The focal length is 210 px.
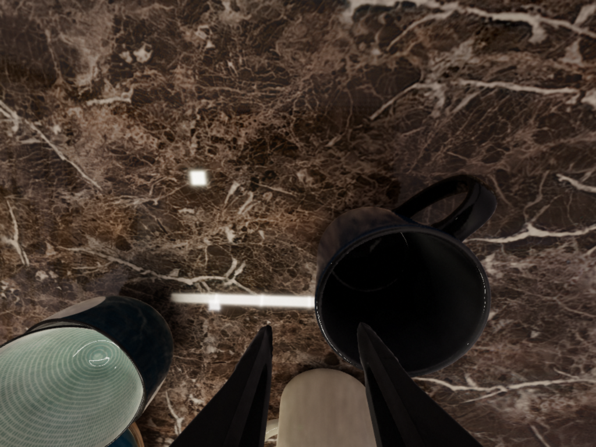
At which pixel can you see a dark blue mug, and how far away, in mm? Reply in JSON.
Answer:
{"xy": [401, 288], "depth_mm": 178}

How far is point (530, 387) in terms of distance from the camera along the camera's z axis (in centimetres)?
21.0

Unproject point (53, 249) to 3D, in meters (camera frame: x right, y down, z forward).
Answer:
(-0.260, 0.028, 0.221)

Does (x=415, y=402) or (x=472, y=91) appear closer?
(x=415, y=402)

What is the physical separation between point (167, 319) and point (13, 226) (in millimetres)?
186

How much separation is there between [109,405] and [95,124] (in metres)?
0.26

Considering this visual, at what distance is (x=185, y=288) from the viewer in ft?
0.71

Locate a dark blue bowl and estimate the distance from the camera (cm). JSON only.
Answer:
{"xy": [131, 319], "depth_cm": 17.8}

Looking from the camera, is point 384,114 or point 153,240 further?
point 153,240

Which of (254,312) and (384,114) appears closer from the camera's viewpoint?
(384,114)

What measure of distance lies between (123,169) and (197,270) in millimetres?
116

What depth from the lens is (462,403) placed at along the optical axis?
0.22 meters

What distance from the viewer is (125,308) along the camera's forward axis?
18.3 centimetres

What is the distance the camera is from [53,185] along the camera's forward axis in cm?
20.4

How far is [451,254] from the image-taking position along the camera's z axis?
0.387ft

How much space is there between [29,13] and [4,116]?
9.2 cm

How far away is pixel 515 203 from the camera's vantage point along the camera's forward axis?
17.3 cm

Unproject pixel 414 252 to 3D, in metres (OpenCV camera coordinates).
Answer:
(0.098, 0.025, 0.174)

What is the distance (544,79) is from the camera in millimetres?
152
